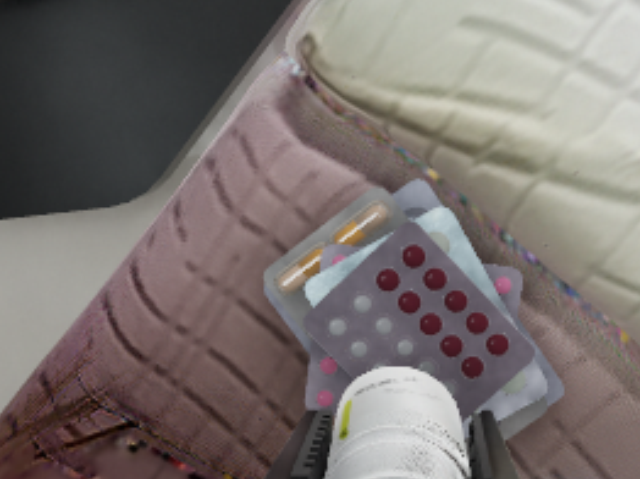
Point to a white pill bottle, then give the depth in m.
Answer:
(404,394), 0.184 m

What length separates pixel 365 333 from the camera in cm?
23.1

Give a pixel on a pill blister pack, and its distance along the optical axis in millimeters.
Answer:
(362,316), 229 millimeters

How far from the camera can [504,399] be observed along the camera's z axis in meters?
0.232

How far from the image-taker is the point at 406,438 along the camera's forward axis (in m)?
0.161

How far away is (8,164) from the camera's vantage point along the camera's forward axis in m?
0.631

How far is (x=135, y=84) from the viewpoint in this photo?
1.986 ft

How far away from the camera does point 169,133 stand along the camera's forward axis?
0.607 meters

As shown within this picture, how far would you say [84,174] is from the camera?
62.3 cm
